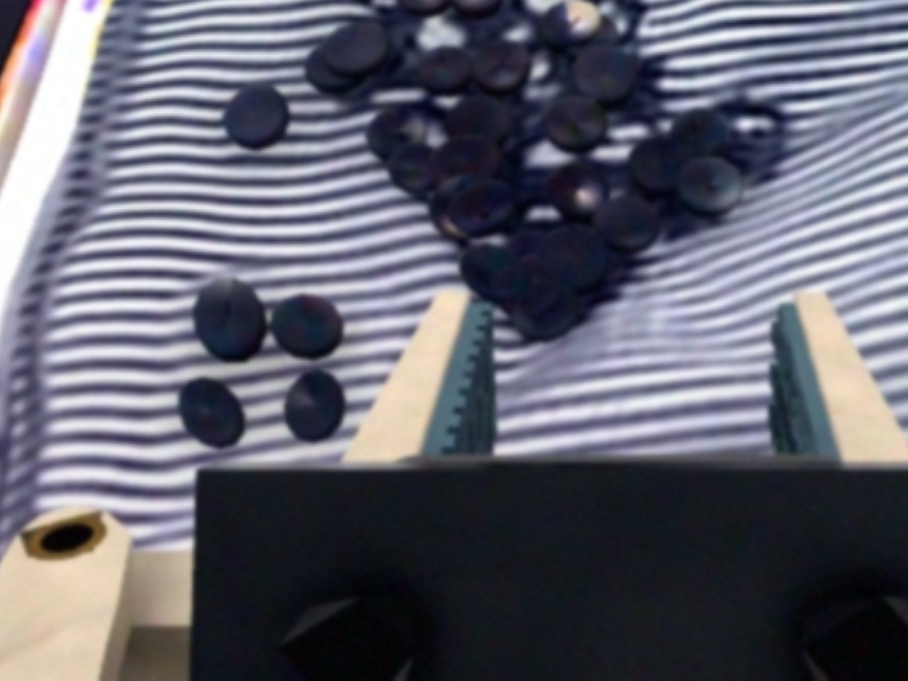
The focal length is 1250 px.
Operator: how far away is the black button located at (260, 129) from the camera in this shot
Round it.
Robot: 11 inches.
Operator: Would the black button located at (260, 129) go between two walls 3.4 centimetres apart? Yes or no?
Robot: Yes.
